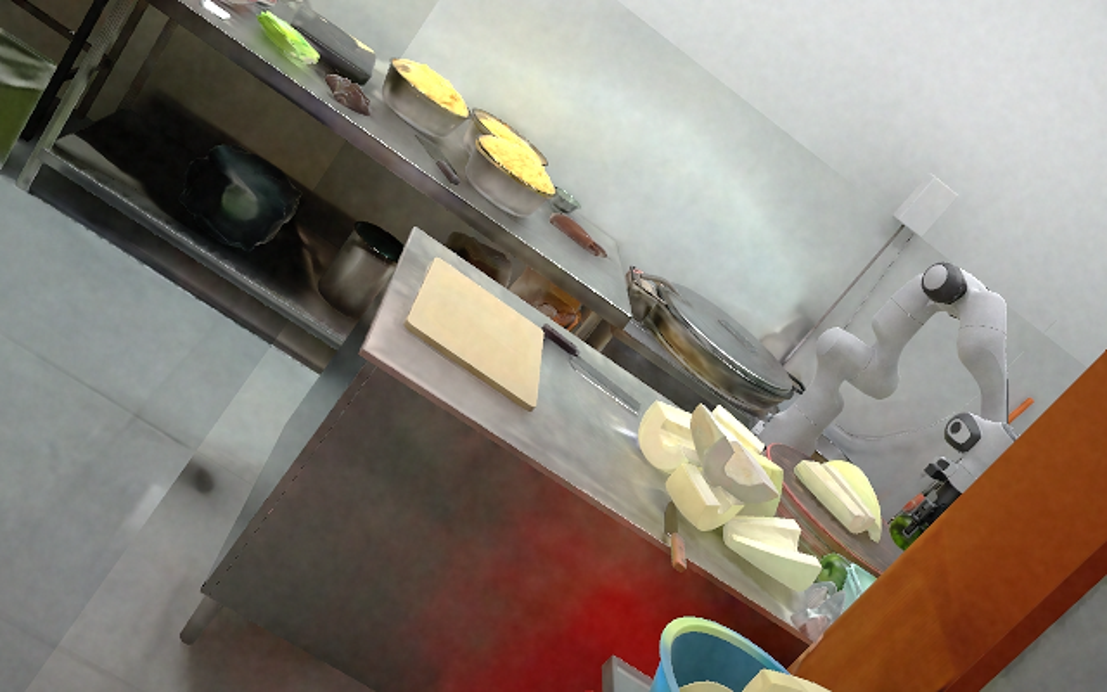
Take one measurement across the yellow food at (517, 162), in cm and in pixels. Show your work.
Real size ~ 28.0 cm
Opposite edges: (481, 136), (553, 188)
Apparent size = sqrt((553 - 481)**2 + (188 - 136)**2) = 89 px
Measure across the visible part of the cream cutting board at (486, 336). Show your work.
Real size ~ 31.3 cm
Opposite edges: (418, 290), (539, 372)
Apparent size = sqrt((539 - 418)**2 + (372 - 290)**2) = 146 px
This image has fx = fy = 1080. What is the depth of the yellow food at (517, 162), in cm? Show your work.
Distance = focal length * real size / apparent size = 1080 * 28.0 / 89 = 339.8 cm
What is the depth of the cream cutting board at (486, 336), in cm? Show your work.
Distance = focal length * real size / apparent size = 1080 * 31.3 / 146 = 231.5 cm
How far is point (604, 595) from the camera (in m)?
2.149
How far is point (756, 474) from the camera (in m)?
2.298
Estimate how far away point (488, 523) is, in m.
2.085
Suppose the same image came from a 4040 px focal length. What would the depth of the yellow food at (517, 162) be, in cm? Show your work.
Distance = focal length * real size / apparent size = 4040 * 28.0 / 89 = 1271.0 cm
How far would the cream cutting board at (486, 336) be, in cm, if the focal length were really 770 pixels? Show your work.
Distance = focal length * real size / apparent size = 770 * 31.3 / 146 = 165.1 cm
